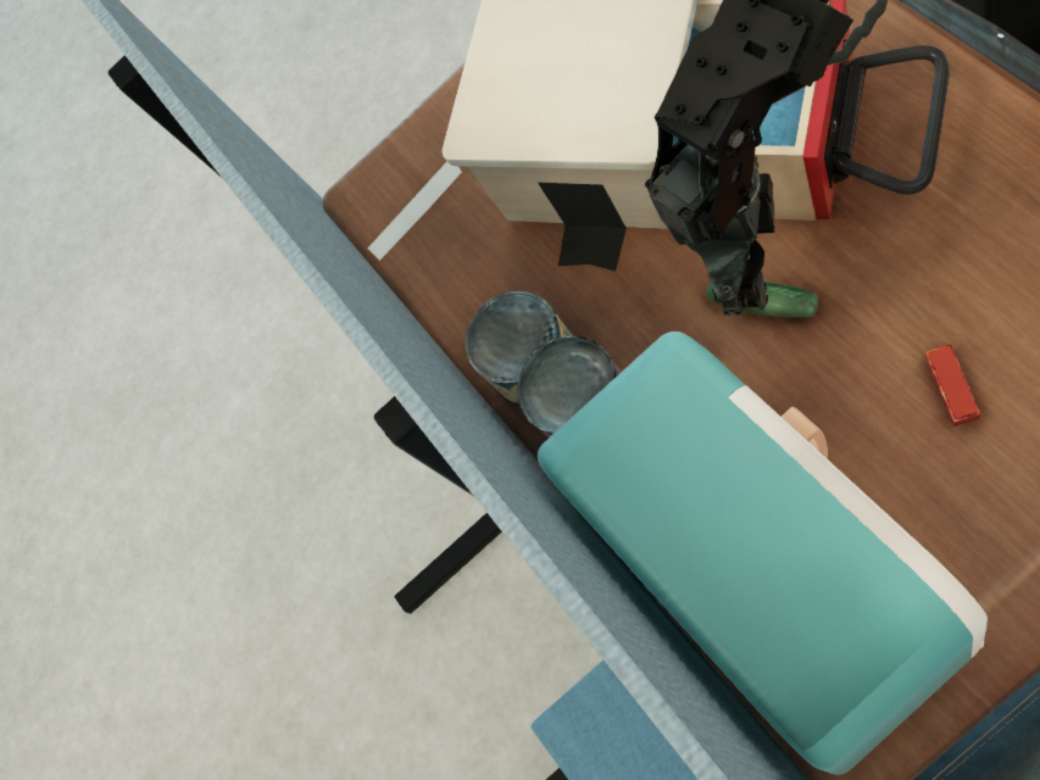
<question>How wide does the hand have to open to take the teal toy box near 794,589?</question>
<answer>0.106m</answer>
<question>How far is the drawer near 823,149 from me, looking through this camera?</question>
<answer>0.681m</answer>
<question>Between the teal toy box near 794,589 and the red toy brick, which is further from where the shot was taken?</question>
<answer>the red toy brick</answer>
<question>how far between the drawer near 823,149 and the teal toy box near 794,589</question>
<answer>0.296m</answer>
